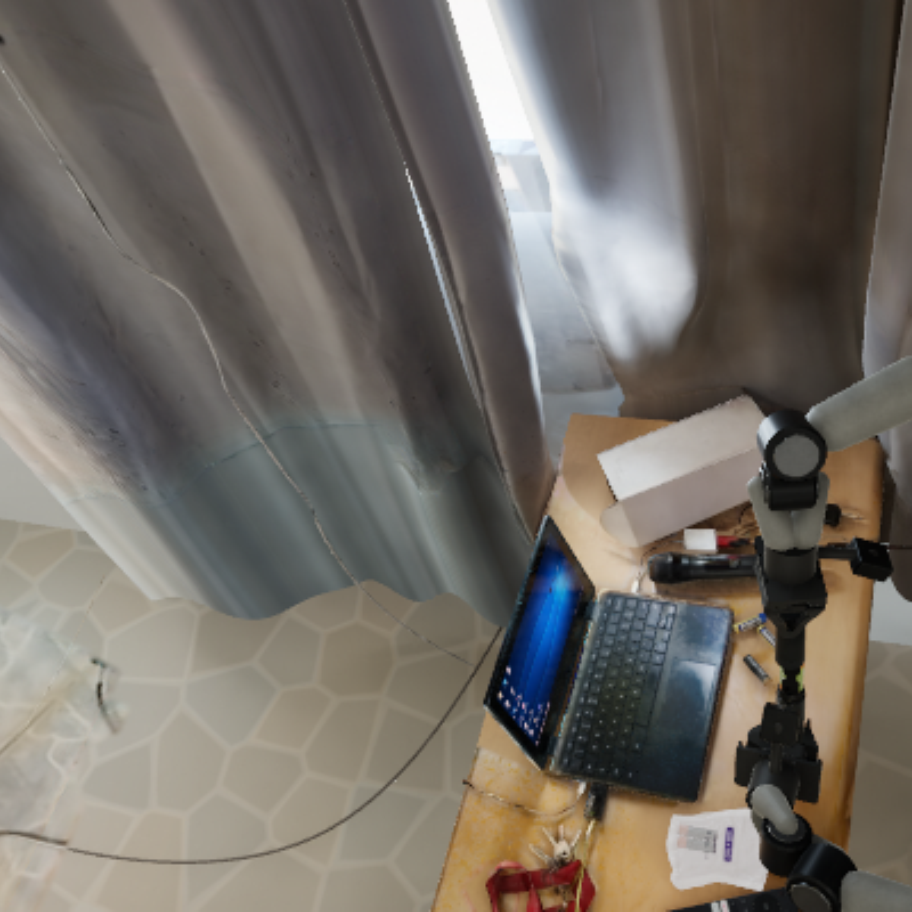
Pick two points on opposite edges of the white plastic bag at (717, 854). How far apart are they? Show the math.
True span ≈ 9.0 cm
Opposite edges: (717, 811), (717, 882)
Span in the image = 882 − 811 = 71 px
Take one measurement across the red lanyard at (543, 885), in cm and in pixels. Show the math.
True span ≈ 12.4 cm
Opposite edges: (485, 885), (579, 885)
Span in the image = 579 − 485 = 94 px
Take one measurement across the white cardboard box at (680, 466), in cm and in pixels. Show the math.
True span ≈ 15.8 cm
Opposite edges: (664, 426), (702, 519)
Span in the image = √((702 − 664)² + (519 − 426)²) = 100 px
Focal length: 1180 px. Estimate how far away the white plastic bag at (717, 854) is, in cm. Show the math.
Distance from the camera = focal length × true span / span in the image = 1180 × 9.0 / 71 = 149.6 cm
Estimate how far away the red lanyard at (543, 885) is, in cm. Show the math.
Distance from the camera = focal length × true span / span in the image = 1180 × 12.4 / 94 = 155.7 cm
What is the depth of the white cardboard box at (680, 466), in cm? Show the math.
Distance from the camera = focal length × true span / span in the image = 1180 × 15.8 / 100 = 186.4 cm
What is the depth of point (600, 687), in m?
1.710
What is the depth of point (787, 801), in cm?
139.1
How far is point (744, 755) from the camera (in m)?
1.443
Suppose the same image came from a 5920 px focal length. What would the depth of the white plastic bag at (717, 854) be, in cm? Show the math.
Distance from the camera = focal length × true span / span in the image = 5920 × 9.0 / 71 = 750.4 cm
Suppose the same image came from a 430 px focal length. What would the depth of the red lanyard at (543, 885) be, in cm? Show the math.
Distance from the camera = focal length × true span / span in the image = 430 × 12.4 / 94 = 56.7 cm
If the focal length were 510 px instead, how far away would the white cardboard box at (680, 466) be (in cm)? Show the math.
Distance from the camera = focal length × true span / span in the image = 510 × 15.8 / 100 = 80.6 cm
